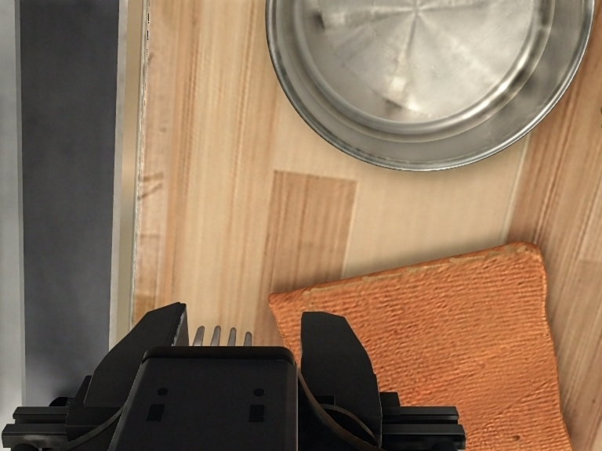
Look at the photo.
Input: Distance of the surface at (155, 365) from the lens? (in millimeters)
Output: Looks like 123 mm.
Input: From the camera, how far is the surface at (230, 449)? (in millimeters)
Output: The depth is 102 mm.
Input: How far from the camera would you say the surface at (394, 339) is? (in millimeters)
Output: Maybe 274 mm.
